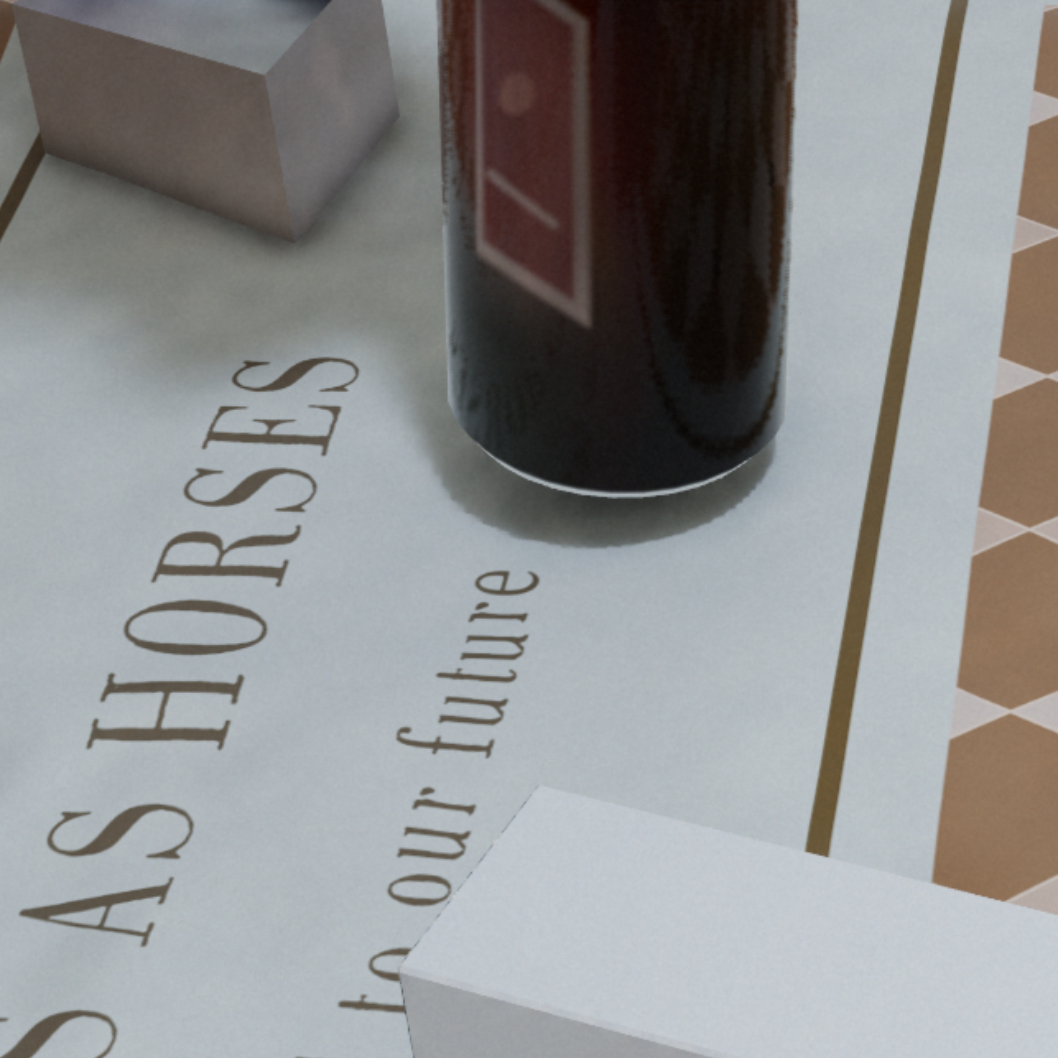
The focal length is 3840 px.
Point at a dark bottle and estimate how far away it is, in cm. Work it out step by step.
Position in the image: (635, 165)
Endpoints: (440, 178), (794, 178)
Size in the image = 794 - 440 = 354 px
Actual size ~ 7.3 cm
Depth = focal length * actual size / size in the image = 3840 * 7.3 / 354 = 79.2 cm
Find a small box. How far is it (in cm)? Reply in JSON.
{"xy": [176, 30], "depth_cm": 92.6}
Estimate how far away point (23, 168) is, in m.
0.967
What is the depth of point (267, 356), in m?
0.896
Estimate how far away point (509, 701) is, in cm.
79.1
